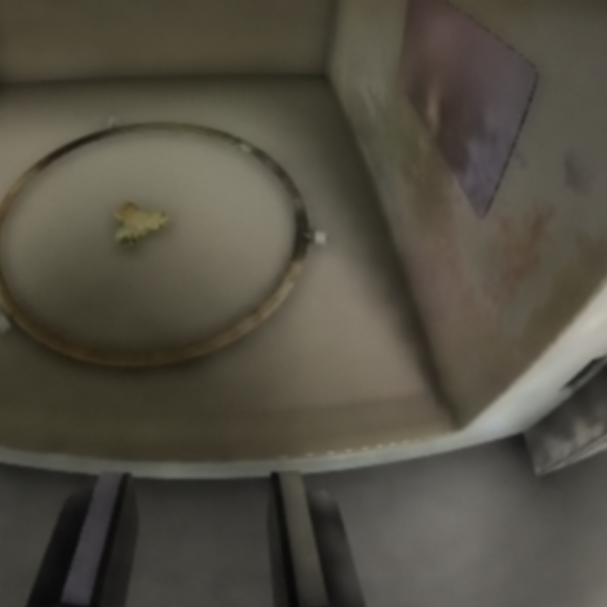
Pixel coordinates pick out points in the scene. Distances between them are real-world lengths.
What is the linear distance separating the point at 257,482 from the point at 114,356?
8.8 cm

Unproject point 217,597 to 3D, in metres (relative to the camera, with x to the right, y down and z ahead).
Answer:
(-0.030, 0.132, 0.182)

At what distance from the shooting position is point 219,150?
0.927 ft

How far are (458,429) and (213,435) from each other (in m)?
0.097

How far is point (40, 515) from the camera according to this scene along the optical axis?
186mm

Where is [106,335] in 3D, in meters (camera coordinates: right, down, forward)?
(-0.087, 0.017, 0.201)

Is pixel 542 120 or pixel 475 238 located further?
pixel 475 238

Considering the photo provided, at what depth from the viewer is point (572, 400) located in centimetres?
18.8

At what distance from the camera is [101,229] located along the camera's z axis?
23.4 centimetres

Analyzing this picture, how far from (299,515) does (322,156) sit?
24.1 centimetres

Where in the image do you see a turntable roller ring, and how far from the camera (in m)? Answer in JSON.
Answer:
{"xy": [101, 356], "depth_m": 0.190}

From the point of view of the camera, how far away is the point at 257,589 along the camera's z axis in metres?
0.187

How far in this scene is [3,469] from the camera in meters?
0.193

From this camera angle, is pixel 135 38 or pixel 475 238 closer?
pixel 475 238

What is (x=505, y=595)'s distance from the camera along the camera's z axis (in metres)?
0.192

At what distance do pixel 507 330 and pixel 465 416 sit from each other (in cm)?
4.7

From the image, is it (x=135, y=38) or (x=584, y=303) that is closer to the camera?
(x=584, y=303)

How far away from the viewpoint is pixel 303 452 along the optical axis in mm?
180
